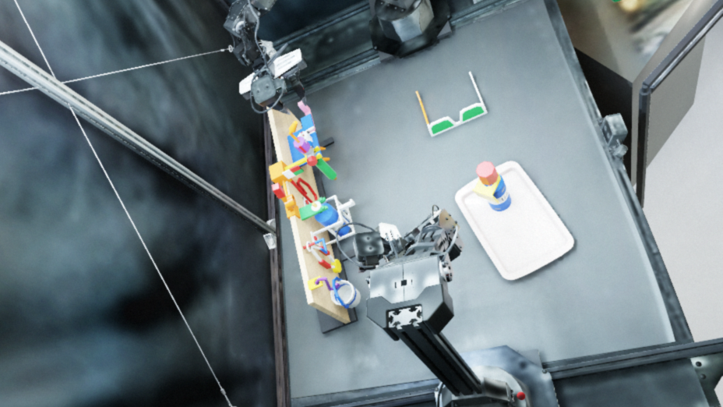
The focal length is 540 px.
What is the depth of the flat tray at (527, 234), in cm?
101.8
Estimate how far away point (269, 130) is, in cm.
146.1
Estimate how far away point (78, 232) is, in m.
0.80
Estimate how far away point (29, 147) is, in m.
0.76
